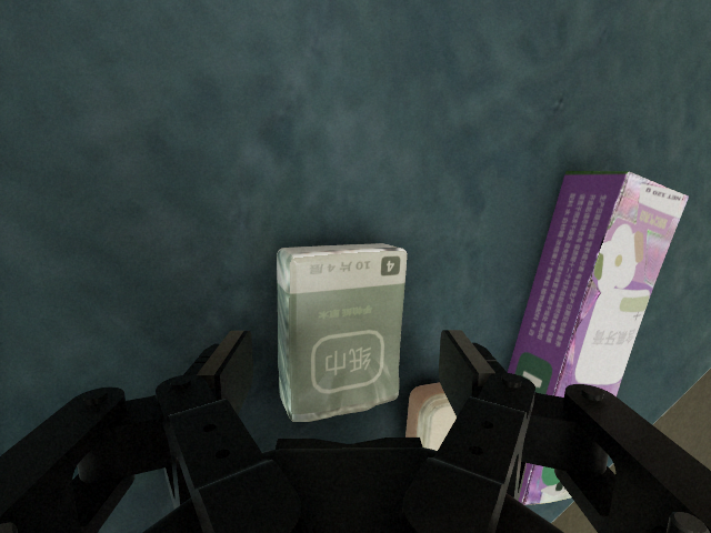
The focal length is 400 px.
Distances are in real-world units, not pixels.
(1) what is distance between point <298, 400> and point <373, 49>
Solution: 0.151 meters
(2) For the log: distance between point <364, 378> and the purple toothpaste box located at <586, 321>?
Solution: 0.124 meters
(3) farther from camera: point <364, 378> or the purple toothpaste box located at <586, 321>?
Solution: the purple toothpaste box located at <586, 321>
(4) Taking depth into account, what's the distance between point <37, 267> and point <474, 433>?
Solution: 0.153 meters
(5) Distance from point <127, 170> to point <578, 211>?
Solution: 0.214 meters
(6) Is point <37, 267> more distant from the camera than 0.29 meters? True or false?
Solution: false
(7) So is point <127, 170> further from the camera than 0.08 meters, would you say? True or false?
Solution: true
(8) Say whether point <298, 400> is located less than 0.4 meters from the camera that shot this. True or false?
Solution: true
